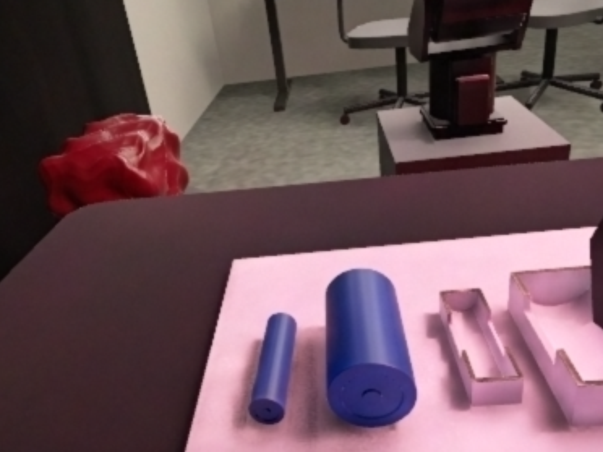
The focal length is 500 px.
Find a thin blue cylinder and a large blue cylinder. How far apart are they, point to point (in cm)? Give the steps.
Thin blue cylinder: at (274, 365), depth ≈ 20.7 cm
Large blue cylinder: at (352, 365), depth ≈ 17.7 cm
Gap across the image ≈ 3.0 cm
Depth gap = 20.7 - 17.7 = 3.0 cm
Total distance = sqrt(gap across the image^2 + depth gap^2) = sqrt(3.0^2 + 3.0^2) = 4.2 cm
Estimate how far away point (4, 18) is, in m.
1.37
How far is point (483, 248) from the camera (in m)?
0.28
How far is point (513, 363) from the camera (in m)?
0.19
